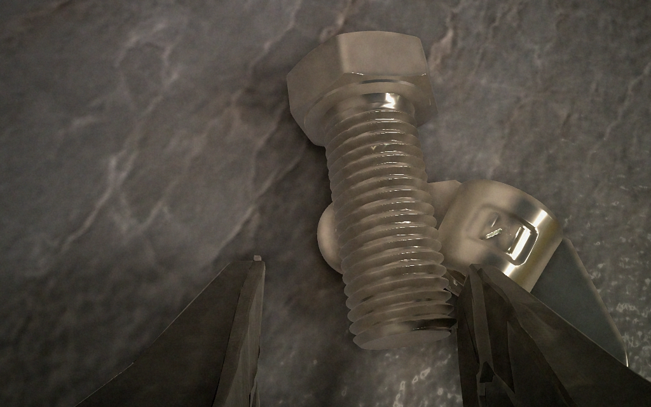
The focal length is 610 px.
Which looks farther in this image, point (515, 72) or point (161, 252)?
point (515, 72)

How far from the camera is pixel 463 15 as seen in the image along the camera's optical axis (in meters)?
0.135

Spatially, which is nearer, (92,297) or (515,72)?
(92,297)

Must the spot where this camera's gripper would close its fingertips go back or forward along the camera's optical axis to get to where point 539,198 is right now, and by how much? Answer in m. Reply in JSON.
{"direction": "forward", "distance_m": 0.034}

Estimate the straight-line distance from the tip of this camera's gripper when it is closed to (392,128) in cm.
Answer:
2.9

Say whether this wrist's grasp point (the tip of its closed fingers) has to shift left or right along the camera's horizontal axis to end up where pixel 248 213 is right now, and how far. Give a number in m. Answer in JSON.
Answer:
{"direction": "left", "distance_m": 0.020}

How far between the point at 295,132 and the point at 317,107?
0.053 feet

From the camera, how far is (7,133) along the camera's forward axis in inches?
4.12

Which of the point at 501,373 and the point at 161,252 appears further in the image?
the point at 161,252

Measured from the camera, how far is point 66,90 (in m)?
0.109

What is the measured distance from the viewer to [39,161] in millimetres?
104

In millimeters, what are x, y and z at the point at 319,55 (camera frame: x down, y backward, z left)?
(-24, -101, 1)

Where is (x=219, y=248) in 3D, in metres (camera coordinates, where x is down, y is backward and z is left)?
(0.008, -0.107, 0.019)

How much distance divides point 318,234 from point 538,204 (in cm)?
3.8

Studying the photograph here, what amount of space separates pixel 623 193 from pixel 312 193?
0.223 feet

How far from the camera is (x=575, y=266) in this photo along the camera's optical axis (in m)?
0.104

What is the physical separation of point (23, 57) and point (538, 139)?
0.334 feet

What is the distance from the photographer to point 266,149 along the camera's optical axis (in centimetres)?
11.5

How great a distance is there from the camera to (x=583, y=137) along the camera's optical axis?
13.2cm

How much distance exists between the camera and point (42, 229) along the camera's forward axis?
3.98 inches

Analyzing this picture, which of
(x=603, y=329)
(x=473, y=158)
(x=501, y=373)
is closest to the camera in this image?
(x=501, y=373)

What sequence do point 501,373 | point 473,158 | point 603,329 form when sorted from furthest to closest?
point 473,158 > point 603,329 > point 501,373

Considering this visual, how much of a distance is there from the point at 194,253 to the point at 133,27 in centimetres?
4.5

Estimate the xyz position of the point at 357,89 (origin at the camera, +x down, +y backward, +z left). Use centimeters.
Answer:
(-1.8, -9.8, -0.5)

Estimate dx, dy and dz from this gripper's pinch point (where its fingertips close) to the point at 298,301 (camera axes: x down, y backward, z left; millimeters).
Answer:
(2, -16, 11)

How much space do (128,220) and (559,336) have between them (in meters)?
0.072

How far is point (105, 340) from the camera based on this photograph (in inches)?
3.87
